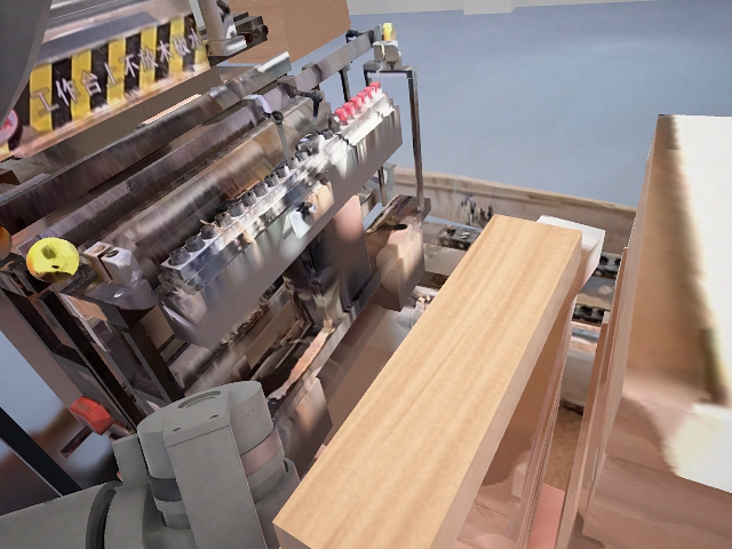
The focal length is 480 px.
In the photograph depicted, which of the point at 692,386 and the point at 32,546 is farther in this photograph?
the point at 32,546

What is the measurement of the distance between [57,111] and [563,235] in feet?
2.332

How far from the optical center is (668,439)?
0.126m

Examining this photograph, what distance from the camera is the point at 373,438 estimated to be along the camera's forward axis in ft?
0.506

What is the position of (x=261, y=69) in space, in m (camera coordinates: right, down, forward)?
(-0.212, -0.417, 0.981)

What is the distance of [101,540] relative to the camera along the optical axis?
30.1 centimetres

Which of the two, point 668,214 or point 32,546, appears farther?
point 32,546

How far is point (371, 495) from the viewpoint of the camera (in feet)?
0.459

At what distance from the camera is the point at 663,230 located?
6.76 inches

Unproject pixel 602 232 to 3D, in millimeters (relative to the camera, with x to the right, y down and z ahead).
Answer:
(152, -27, 312)

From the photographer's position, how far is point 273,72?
1.017 meters

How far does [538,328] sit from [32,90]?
2.372 ft

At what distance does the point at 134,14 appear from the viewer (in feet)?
2.422

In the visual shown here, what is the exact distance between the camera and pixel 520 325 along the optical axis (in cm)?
18.3

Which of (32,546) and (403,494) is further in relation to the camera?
(32,546)

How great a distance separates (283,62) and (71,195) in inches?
21.42

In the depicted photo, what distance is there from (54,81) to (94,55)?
0.075 m

